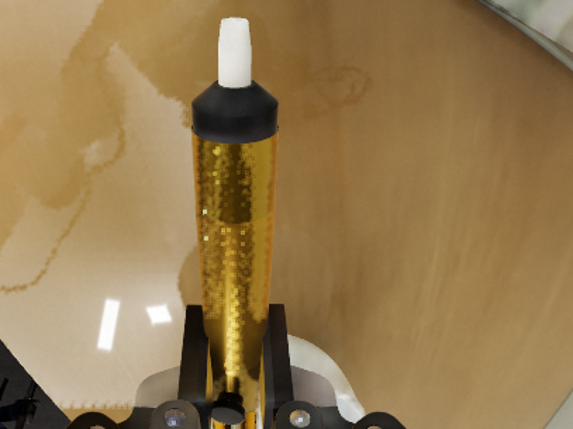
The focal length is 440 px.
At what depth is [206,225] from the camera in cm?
9.7

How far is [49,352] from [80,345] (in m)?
0.031

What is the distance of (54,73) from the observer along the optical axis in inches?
6.80

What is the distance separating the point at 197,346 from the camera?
11.8 centimetres

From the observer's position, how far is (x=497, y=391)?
37.8cm

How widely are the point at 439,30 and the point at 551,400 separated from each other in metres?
0.442

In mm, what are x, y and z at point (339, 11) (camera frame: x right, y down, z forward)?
(24, -87, 174)

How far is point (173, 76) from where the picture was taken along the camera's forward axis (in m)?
0.183

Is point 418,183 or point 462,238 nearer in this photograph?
point 418,183

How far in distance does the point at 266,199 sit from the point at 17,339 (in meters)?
0.279

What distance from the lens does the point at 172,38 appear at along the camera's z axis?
0.173 metres

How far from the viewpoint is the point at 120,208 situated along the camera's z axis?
21.9cm

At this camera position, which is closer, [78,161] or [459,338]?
[78,161]

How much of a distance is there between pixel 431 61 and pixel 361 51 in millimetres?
35

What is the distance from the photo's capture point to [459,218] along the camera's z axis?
24.5 cm

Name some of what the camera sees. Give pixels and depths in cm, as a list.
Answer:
- gold desoldering pump [227,234]: 9.6 cm

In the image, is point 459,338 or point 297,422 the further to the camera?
point 459,338

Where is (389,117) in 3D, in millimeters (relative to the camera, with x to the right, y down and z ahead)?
(50, -47, 205)
